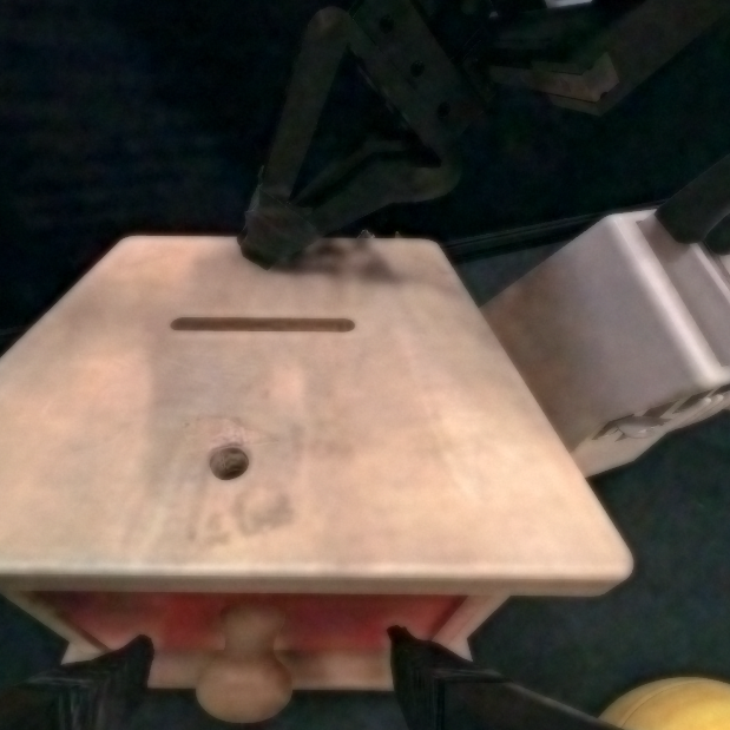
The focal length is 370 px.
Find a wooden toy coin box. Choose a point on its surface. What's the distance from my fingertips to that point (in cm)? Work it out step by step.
Where the fingertips would meet: at (272, 644), depth: about 9.5 cm
Wooden toy coin box: at (326, 400), depth: about 9.4 cm
Forward = object depth - fingertip depth = 9.4 - 9.5 = -0.1 cm
Right of the fingertips: about 1.4 cm
Down from the fingertips: about -6.3 cm
Distance = sqrt(forward^2 + right^2 + down^2) = sqrt((-0.1)^2 + 1.4^2 + (-6.3)^2) = 6.5 cm
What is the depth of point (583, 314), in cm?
14.1
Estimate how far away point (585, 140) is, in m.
0.404
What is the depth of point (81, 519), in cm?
7.0
